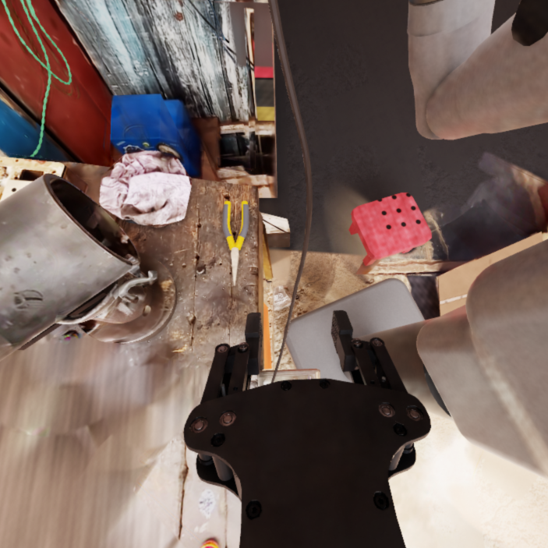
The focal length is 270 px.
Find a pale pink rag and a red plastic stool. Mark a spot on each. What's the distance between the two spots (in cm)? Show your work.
Pale pink rag: pixel (129, 185), depth ≈ 49.8 cm
Red plastic stool: pixel (377, 228), depth ≈ 117.8 cm
Offset in the image plane ≈ 67.4 cm
Depth offset = 117.8 - 49.8 = 68.0 cm
Distance = √(offset in the image plane² + depth offset²) = √(67.4² + 68.0²) = 95.7 cm
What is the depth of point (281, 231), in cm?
116.9
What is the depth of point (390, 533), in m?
0.072
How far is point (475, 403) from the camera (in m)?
0.301
